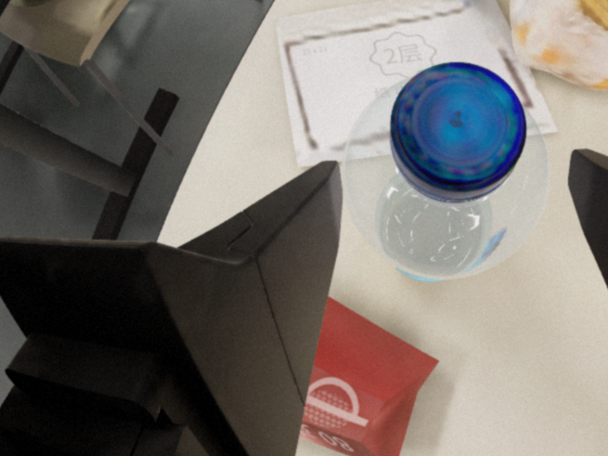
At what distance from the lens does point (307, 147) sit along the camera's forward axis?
12.25 inches

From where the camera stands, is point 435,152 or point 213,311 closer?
point 213,311

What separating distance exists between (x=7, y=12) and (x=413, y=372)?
44.07 inches

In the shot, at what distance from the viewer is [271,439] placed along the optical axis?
70 mm

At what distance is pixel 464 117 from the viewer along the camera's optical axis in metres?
0.094

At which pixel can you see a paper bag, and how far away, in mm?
(553, 35), 252 mm

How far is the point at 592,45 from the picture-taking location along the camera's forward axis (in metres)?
0.244

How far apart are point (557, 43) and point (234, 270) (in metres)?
0.292

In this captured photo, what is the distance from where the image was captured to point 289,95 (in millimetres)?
320

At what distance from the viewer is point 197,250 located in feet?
0.224

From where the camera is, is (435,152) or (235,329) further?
(435,152)

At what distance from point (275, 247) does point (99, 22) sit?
0.870 metres

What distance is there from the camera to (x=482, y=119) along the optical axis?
9.3 cm

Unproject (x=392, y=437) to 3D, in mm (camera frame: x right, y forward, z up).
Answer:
(45, 244, -123)

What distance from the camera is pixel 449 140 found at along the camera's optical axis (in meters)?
0.094

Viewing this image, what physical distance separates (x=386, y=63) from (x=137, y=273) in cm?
29.8

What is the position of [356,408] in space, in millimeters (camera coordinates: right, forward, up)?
(25, 240, -100)
